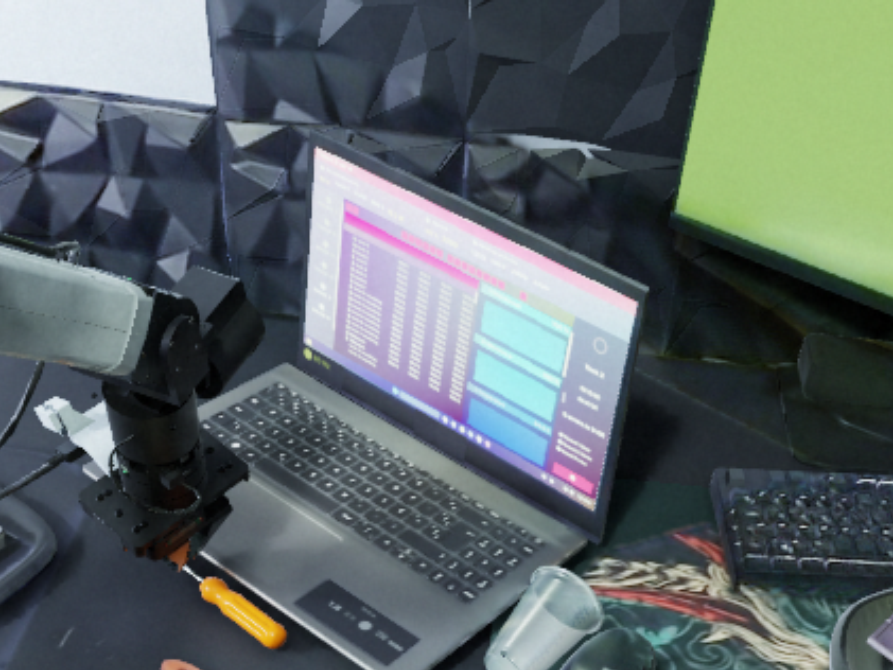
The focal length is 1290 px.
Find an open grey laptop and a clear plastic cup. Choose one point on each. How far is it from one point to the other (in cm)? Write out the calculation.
Open grey laptop: pixel (467, 308), depth ≈ 108.8 cm
Clear plastic cup: pixel (556, 624), depth ≈ 97.4 cm
Offset in the image plane ≈ 26.9 cm
Depth offset = 108.8 − 97.4 = 11.4 cm
Straight-line distance = √(offset in the image plane² + depth offset²) = √(26.9² + 11.4²) = 29.2 cm
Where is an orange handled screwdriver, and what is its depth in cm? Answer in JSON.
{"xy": [238, 605], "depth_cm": 99.3}
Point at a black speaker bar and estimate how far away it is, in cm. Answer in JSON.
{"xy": [847, 372], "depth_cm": 130.0}
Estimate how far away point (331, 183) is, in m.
1.122
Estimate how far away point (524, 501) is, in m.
1.137
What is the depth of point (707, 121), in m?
1.217
